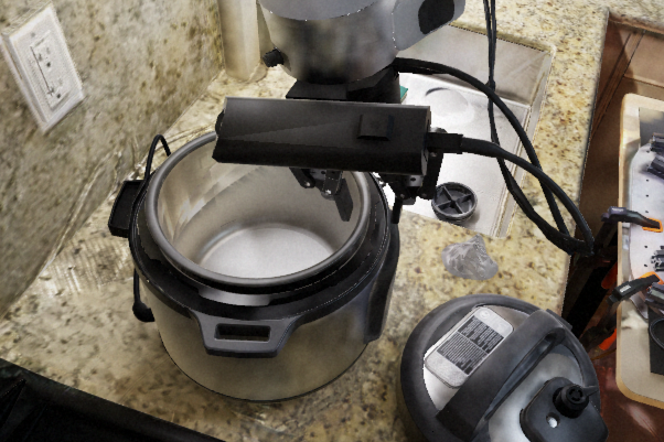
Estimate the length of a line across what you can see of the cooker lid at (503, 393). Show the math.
True span ≈ 20.8 cm
Opposite edges: (397, 402), (598, 386)
Span in the image = √((598 − 397)² + (402 − 386)²) = 202 px
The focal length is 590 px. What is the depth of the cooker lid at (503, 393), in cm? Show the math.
Depth = focal length × true span ÷ span in the image = 590 × 20.8 ÷ 202 = 60.8 cm
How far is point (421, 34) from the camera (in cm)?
39.4
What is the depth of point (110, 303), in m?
0.684
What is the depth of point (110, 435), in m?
0.540
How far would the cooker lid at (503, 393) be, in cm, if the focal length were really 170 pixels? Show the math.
Depth = focal length × true span ÷ span in the image = 170 × 20.8 ÷ 202 = 17.5 cm
